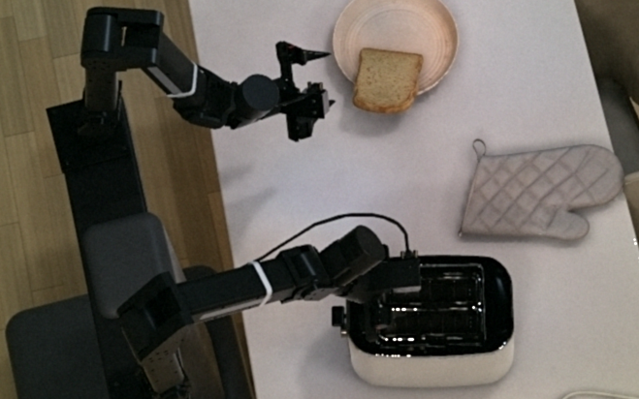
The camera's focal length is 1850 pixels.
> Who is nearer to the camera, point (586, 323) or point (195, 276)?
Point (586, 323)
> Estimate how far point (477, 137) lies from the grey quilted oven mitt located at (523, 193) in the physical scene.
Around 0.5 feet
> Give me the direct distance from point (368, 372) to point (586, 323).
Around 1.3 feet
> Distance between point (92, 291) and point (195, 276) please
Around 2.4 feet
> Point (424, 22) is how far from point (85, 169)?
Around 2.3 feet
